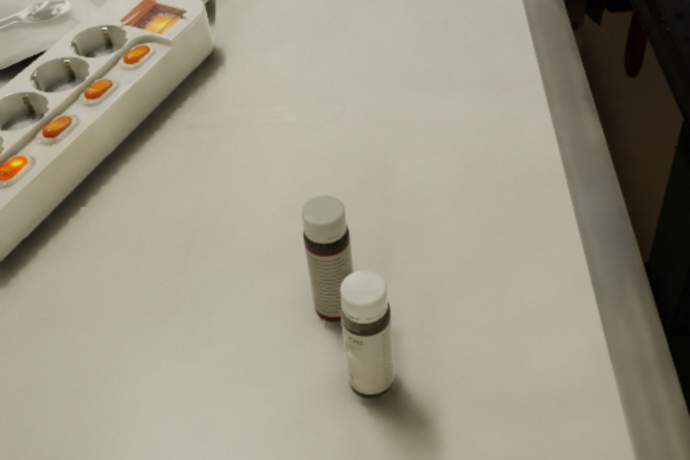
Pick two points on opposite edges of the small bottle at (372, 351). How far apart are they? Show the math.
Actual size ≈ 2.4 cm
Endpoints: (345, 354), (393, 350)
Size in pixels = sqrt((393 - 345)^2 + (354 - 350)^2) = 48 px
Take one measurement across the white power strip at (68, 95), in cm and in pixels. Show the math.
Actual size ≈ 8.3 cm
Endpoints: (34, 61), (117, 144)
Size in pixels = sqrt((117 - 34)^2 + (144 - 61)^2) = 117 px
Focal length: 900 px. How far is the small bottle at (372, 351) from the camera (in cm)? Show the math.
Depth = focal length * actual size / size in pixels = 900 * 2.4 / 48 = 45.0 cm
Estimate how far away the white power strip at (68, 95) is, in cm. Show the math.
Depth = focal length * actual size / size in pixels = 900 * 8.3 / 117 = 63.8 cm
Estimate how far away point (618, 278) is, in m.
0.52
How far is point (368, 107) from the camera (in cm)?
63.5
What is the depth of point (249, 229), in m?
0.55
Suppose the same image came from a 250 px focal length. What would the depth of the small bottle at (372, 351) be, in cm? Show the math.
Depth = focal length * actual size / size in pixels = 250 * 2.4 / 48 = 12.5 cm
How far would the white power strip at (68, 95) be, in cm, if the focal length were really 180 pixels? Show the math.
Depth = focal length * actual size / size in pixels = 180 * 8.3 / 117 = 12.8 cm
